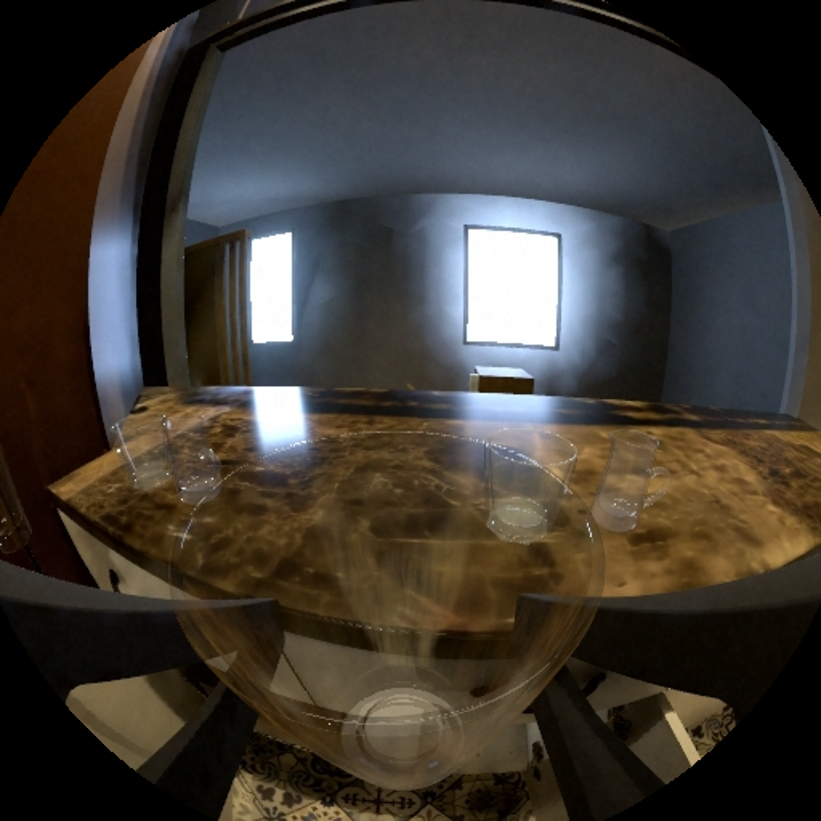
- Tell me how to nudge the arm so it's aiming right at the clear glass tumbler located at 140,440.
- left: 305 mm and up: 41 mm
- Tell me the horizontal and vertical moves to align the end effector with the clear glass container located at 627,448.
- right: 189 mm and up: 38 mm
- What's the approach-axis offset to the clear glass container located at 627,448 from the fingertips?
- 155 mm
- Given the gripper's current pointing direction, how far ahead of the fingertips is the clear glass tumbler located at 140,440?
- 197 mm
